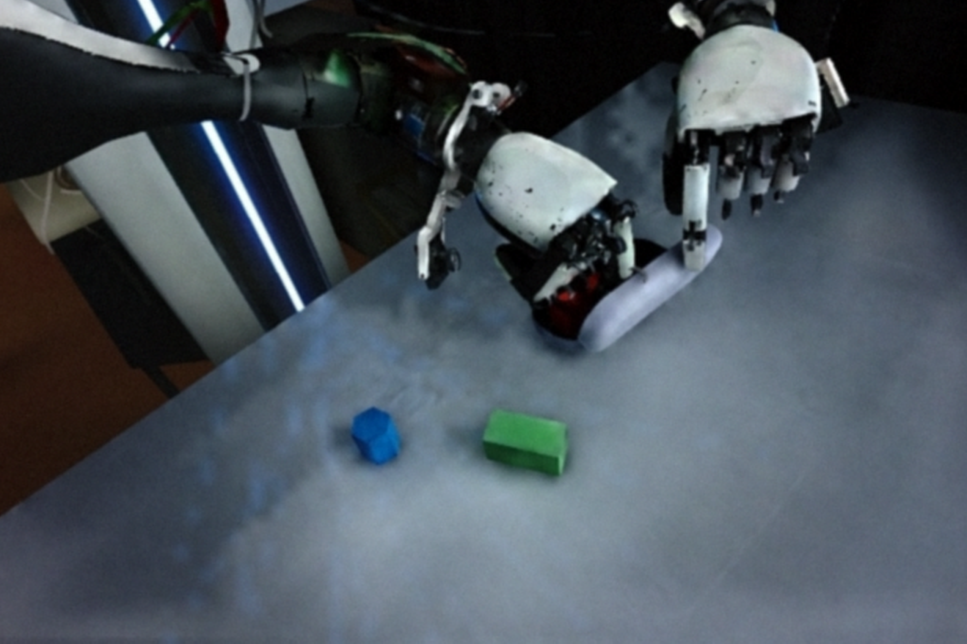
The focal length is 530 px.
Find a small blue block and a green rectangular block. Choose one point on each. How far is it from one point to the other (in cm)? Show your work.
Small blue block: pixel (385, 442), depth ≈ 41.5 cm
Green rectangular block: pixel (540, 437), depth ≈ 39.5 cm
Offset in the image plane ≈ 11.9 cm
Depth offset = 41.5 - 39.5 = 2.0 cm
Distance = sqrt(offset in the image plane^2 + depth offset^2) = sqrt(11.9^2 + 2.0^2) = 12.1 cm
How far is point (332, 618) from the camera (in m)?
0.35
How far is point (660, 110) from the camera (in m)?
0.79
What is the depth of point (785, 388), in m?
0.43
